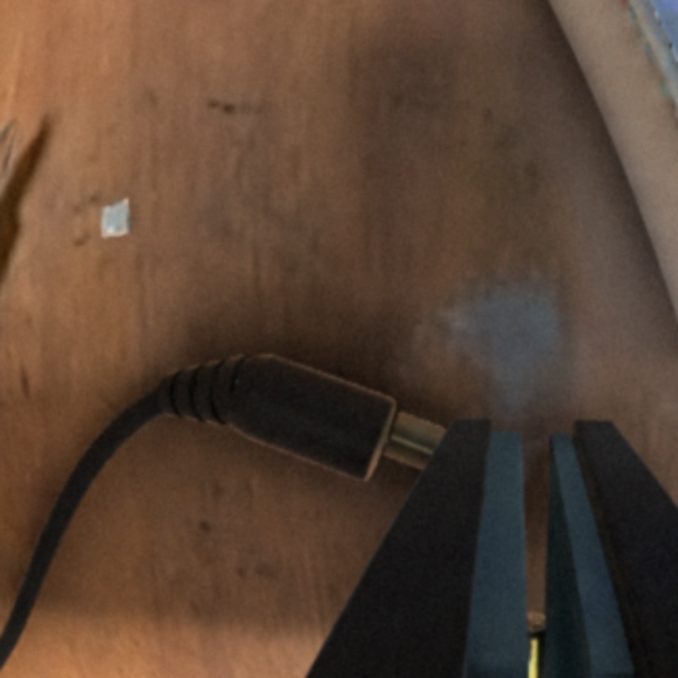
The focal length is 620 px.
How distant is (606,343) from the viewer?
0.215ft

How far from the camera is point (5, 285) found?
8.6cm

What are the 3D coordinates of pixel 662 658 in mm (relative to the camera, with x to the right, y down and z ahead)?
(14, 14, 21)

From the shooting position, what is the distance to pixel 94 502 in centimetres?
8.8

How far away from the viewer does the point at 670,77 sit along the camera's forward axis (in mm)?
38

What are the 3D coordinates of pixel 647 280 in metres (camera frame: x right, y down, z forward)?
(0.034, -0.008, 0.063)

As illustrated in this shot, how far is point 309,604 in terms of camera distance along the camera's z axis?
8.1 cm

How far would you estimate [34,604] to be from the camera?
0.305 ft

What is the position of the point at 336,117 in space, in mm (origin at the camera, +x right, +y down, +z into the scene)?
(-1, -26, 70)

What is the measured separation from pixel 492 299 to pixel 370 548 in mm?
36

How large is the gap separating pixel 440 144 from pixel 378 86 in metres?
0.010

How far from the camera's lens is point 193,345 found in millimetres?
79

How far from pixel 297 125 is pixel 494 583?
2.26 inches

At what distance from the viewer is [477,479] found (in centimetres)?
4.5

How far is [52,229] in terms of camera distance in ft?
0.269
